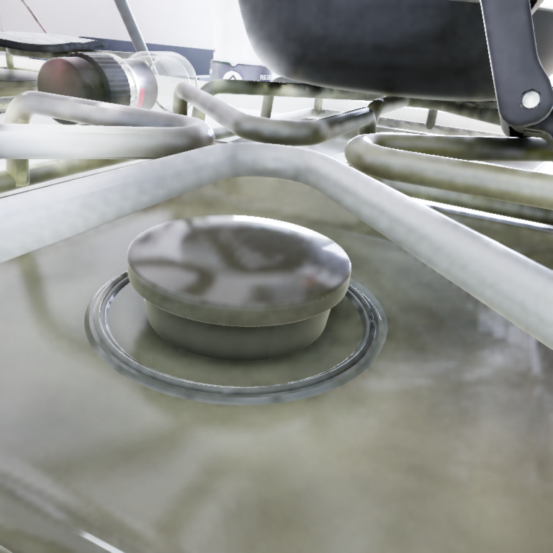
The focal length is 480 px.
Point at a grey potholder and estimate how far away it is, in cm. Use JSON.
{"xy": [50, 44], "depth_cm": 40.3}
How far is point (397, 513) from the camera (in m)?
0.086
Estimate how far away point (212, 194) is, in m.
0.244
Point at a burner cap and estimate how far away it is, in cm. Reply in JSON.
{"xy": [270, 264], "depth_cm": 12.7}
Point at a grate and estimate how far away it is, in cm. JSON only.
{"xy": [390, 193], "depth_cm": 8.3}
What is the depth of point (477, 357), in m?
0.134
